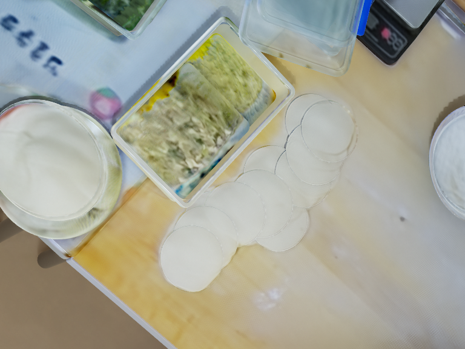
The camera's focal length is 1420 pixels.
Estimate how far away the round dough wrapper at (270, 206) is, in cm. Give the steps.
True span: about 11.5 cm
Opposite edges: (256, 169), (280, 231)
Span in the image = sqrt((280 - 256)^2 + (231 - 169)^2) = 66 px
Distance = focal length * true span / span in the image = 1420 * 11.5 / 66 = 247.4 cm
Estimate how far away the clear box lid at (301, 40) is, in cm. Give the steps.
True span: about 21.0 cm
Opposite edges: (240, 19), (351, 58)
Span in the image = sqrt((351 - 240)^2 + (58 - 19)^2) = 118 px
Distance = focal length * true span / span in the image = 1420 * 21.0 / 118 = 252.7 cm
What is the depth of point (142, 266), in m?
2.366
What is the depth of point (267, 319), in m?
2.427
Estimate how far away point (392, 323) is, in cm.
250.5
